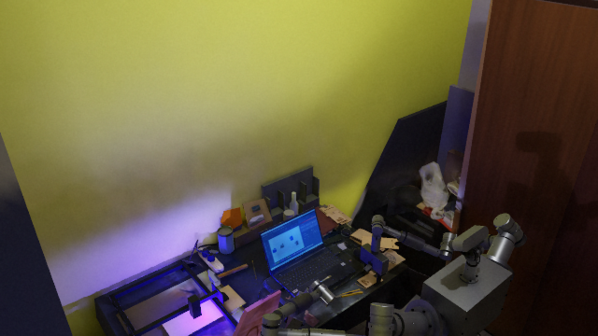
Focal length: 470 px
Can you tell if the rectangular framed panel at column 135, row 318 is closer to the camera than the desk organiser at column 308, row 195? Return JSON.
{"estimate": true}
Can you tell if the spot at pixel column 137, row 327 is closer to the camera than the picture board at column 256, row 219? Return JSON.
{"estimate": true}
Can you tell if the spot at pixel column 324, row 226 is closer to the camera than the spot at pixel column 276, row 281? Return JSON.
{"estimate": false}
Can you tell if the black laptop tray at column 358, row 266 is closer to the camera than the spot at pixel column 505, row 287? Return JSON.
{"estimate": false}
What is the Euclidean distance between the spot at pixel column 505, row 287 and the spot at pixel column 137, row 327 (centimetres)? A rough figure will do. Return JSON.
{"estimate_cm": 154}
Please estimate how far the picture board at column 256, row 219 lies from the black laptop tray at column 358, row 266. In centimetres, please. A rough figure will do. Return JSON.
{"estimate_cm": 61}
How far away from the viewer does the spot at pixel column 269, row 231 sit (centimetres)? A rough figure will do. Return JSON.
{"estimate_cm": 232}
